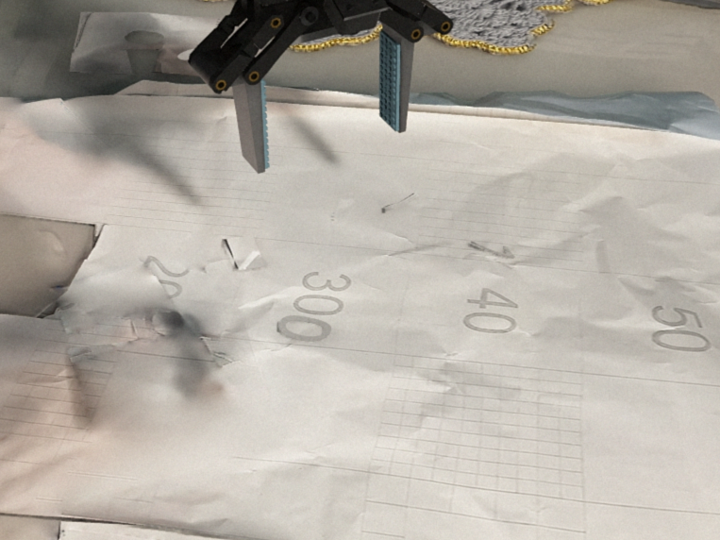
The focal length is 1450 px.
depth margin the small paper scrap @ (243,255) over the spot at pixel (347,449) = 0.143m
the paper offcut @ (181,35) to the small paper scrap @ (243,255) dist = 0.305m
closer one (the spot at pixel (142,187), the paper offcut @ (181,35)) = The spot at pixel (142,187)
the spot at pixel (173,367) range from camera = 0.817m
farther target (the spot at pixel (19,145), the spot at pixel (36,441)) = The spot at pixel (19,145)
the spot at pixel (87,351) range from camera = 0.828m
